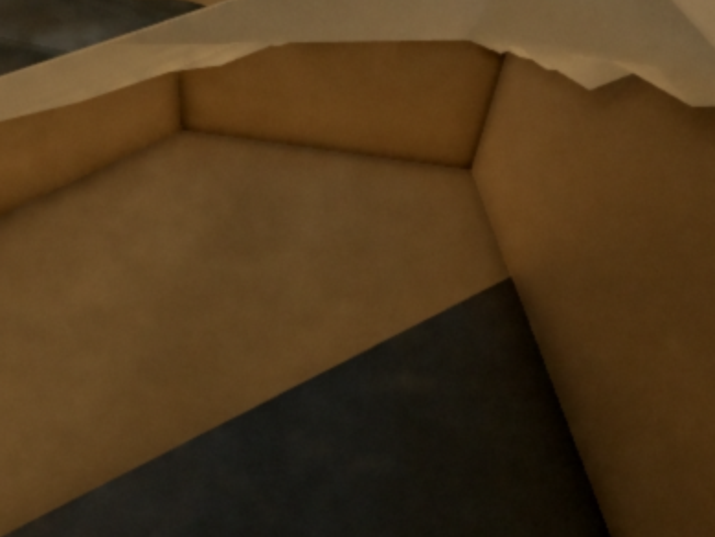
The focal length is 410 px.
The range from the camera to pixel <61, 412> is three inches.
From the lens, pixel <537, 451> is about four inches away.
Looking through the camera, pixel <625, 293> is about four inches away.
Relative to the camera, pixel <105, 148> sits at a depth of nine inches.
Of pixel <311, 140> and pixel <572, 39>, the shallower in depth is pixel <572, 39>.
Pixel <427, 142> has a depth from the camera of twelve inches.
